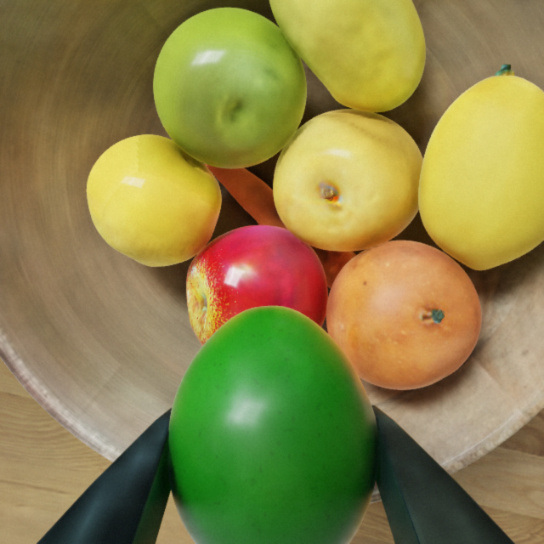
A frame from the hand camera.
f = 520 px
Which one is closer to the fingertips here, the orange fruit at pixel (x=383, y=311) or the yellow fruit at pixel (x=155, y=178)? Return JSON.

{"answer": "orange fruit"}

State whether the yellow round fruit at pixel (x=361, y=153) appears left or right of the gripper. Return JSON.

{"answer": "right"}

Is the gripper going to be short of the yellow round fruit at pixel (x=361, y=153) even after moving 5 cm in the direction it points? Return JSON.

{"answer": true}

What vertical jog, in the gripper's own frame, puts the fingertips in line with the yellow round fruit at pixel (x=361, y=153) in cm? Return JSON. Use signs: + is down.

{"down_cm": -8.7}

